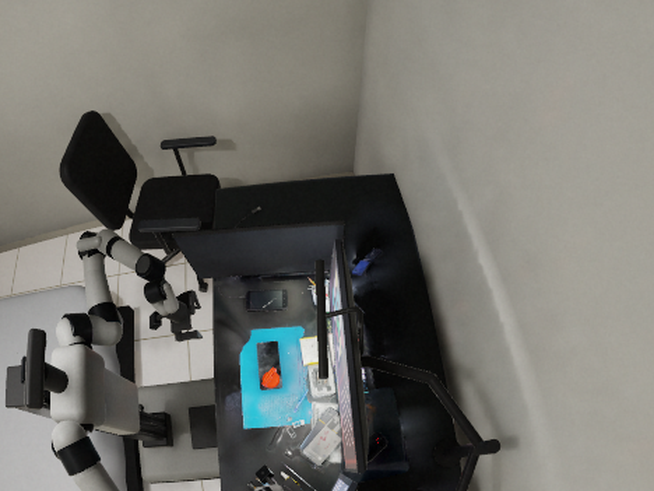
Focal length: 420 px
What is the depth value of the point at x=274, y=420, in m? No need to be exact. around 1.2 metres
What is the depth value of the blue mat at x=270, y=403, in m? No need to be exact. around 1.3 metres
What is the depth value of the grey phone screen at x=315, y=449, in m? No need to be exact. around 1.2 metres
What is the depth value of the office chair at x=169, y=199, in m? No need to be exact. around 2.1 metres
What is the depth value of the point at x=433, y=256, in m? No need to be exact. around 1.4 metres
What is the depth value of the point at x=591, y=25, in m? No need to be exact. around 0.5 metres
